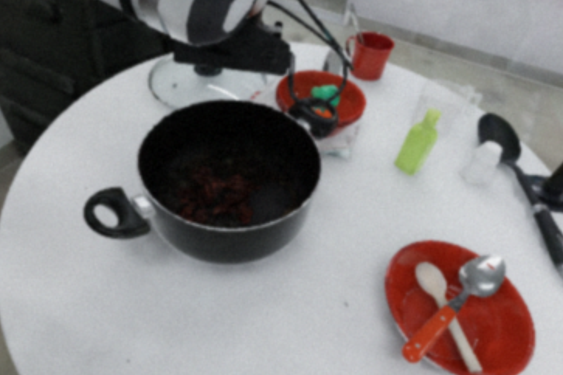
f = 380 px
Query: The black cooking pot at (x=239, y=248): how wide? (in metres)
Result: 0.259
Query: How far is the spoon at (x=490, y=279) from me, looking through this camera? (in metres)
Result: 0.463
Query: Could you estimate how far the black serving spoon at (x=546, y=223) is from the camera? (in metres)
Result: 0.564
